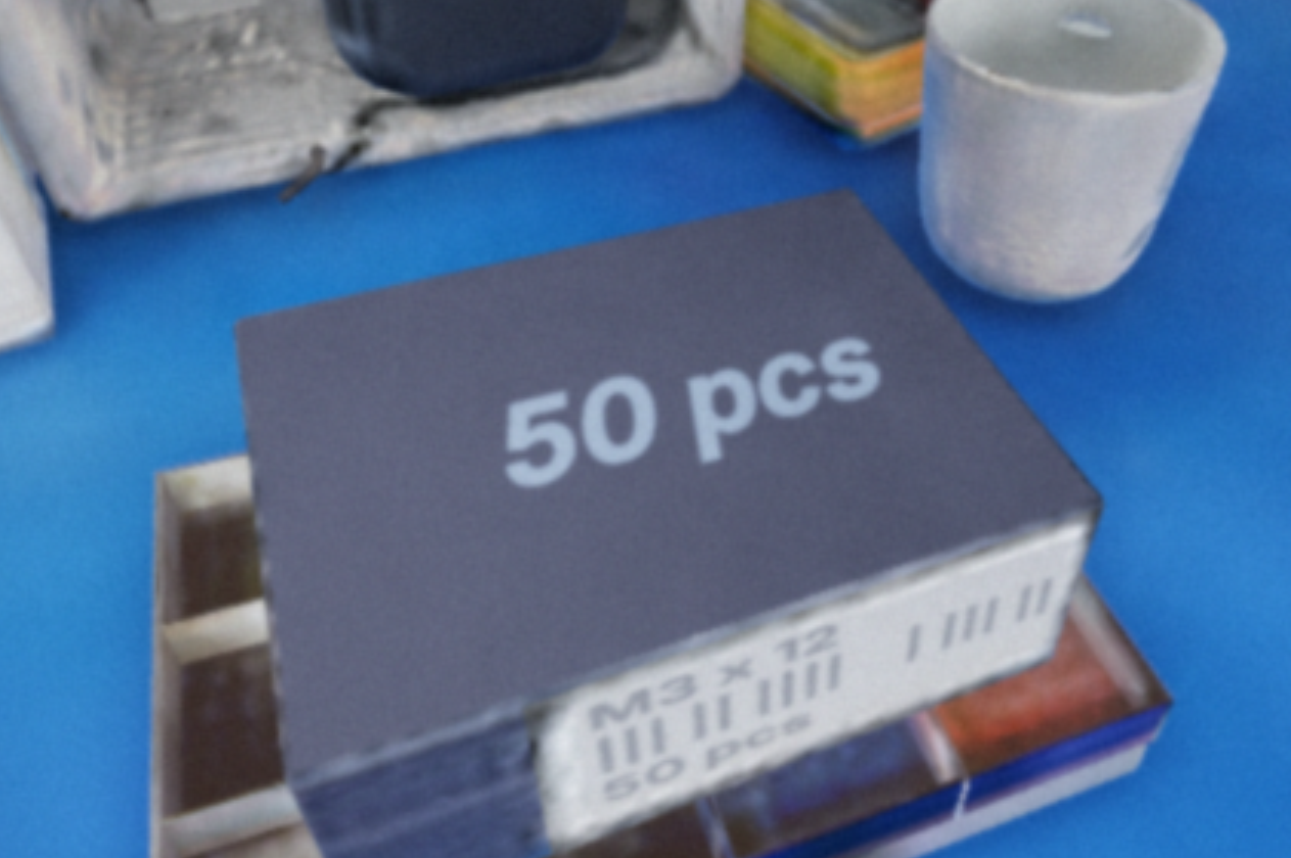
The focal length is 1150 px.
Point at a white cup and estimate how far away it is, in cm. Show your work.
Location: (1065, 188)
Endpoints: (923, 86), (1177, 171)
Apparent size = √((1177 − 923)² + (171 − 86)²) = 268 px
Physical size ≈ 7.8 cm
Depth = focal length × physical size / apparent size = 1150 × 7.8 / 268 = 33.5 cm
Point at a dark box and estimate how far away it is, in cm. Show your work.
Location: (722, 525)
Endpoints: (266, 636), (993, 364)
Apparent size = √((993 − 266)² + (636 − 364)²) = 776 px
Physical size ≈ 13.8 cm
Depth = focal length × physical size / apparent size = 1150 × 13.8 / 776 = 20.5 cm
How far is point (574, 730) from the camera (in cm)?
18.1
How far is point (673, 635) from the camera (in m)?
0.182
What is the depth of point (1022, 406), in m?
0.224
